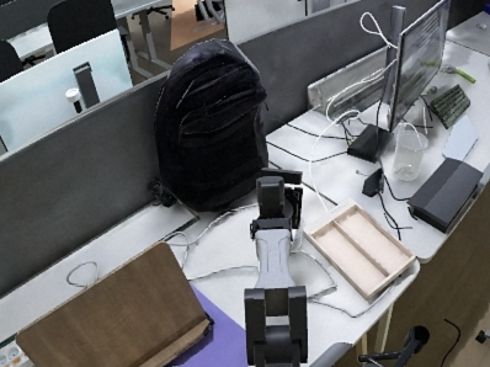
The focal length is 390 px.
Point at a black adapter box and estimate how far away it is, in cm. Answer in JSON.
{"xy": [368, 143], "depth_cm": 136.5}
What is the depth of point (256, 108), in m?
1.172
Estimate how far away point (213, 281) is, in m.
1.036
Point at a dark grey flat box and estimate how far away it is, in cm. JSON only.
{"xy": [438, 197], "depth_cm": 109.7}
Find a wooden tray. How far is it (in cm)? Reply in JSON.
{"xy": [368, 266], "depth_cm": 100.4}
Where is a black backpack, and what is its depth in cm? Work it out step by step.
Location: (202, 131)
Edges: (204, 211), (220, 39)
Apparent size = √((220 - 204)² + (211 - 39)²) = 173 px
Actual size ≈ 51.5 cm
Depth = focal length × actual size / apparent size = 390 × 51.5 / 173 = 116.1 cm
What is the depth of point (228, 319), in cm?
94.3
